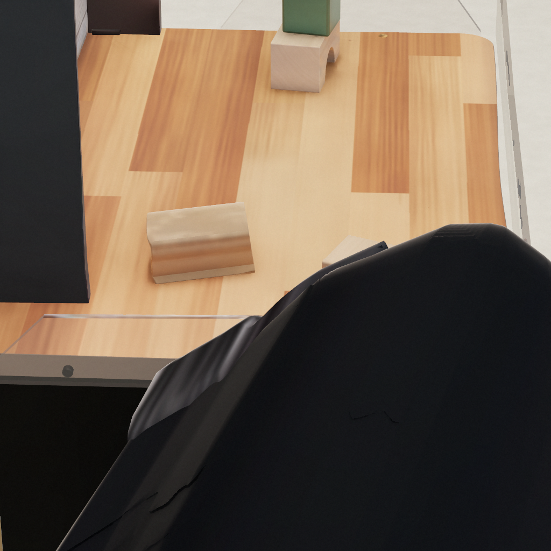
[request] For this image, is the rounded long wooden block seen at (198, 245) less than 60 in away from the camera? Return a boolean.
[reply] true
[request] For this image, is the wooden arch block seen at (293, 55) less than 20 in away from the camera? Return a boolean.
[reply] false
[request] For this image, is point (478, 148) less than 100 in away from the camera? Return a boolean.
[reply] true
